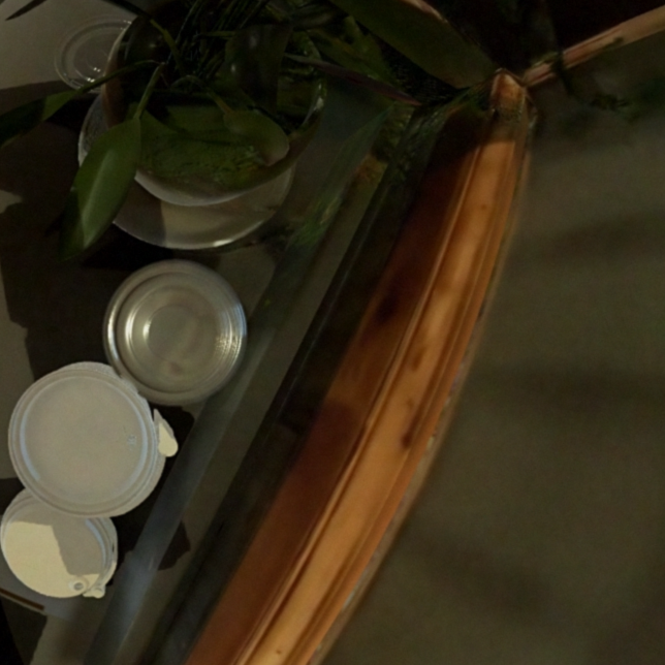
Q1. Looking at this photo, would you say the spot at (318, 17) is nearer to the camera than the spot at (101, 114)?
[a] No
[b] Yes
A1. [b] Yes

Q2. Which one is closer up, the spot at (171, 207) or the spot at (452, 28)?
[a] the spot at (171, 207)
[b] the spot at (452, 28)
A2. [b] the spot at (452, 28)

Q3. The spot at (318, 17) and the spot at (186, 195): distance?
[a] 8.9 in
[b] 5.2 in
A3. [b] 5.2 in

